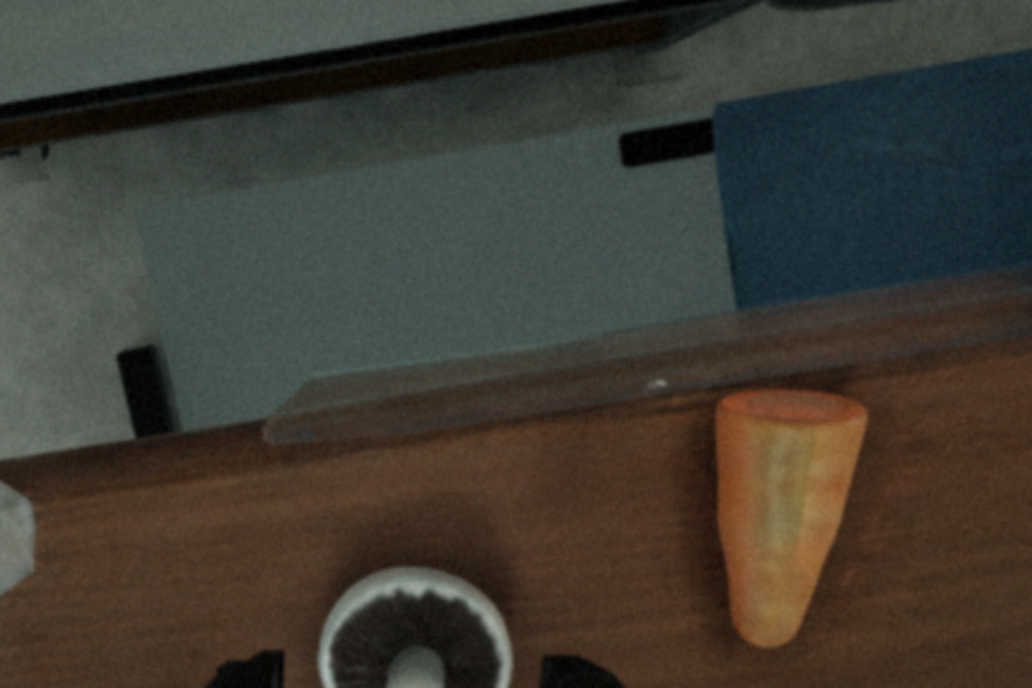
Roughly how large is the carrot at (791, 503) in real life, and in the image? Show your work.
Physical size ~ 5.6 cm
Edges: (791, 390), (791, 637)
Apparent size = 637 - 390 = 247 px
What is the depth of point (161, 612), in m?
0.26
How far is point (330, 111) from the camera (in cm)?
85.4
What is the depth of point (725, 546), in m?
0.24
